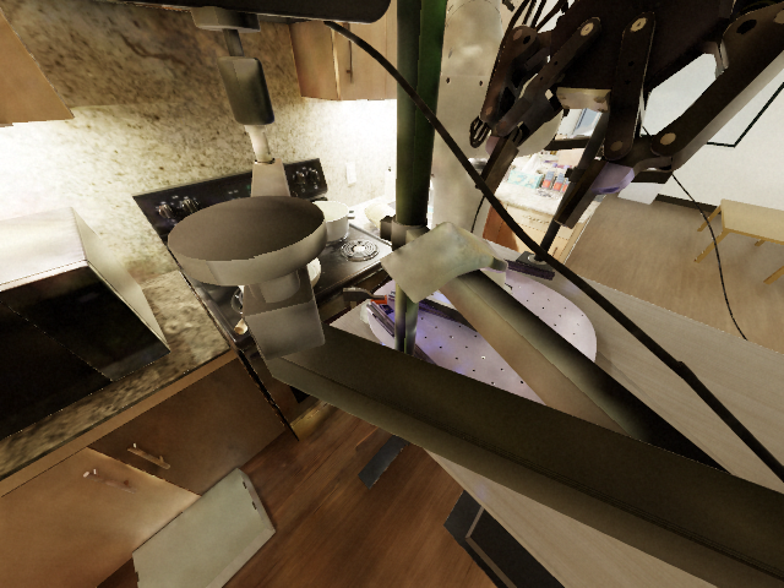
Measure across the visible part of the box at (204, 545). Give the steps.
Real size ≈ 32.2 cm
Edge pixels: (179, 514), (230, 578)
Size in pixels = sqrt((230 - 179)^2 + (578 - 514)^2) = 82 px
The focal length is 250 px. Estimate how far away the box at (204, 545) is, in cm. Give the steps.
Depth = focal length * real size / size in pixels = 250 * 32.2 / 82 = 98.2 cm
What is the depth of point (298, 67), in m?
1.08
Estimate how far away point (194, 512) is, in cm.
104.2
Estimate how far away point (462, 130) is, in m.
0.38
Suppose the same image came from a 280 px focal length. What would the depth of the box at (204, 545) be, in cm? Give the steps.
Depth = focal length * real size / size in pixels = 280 * 32.2 / 82 = 110.0 cm
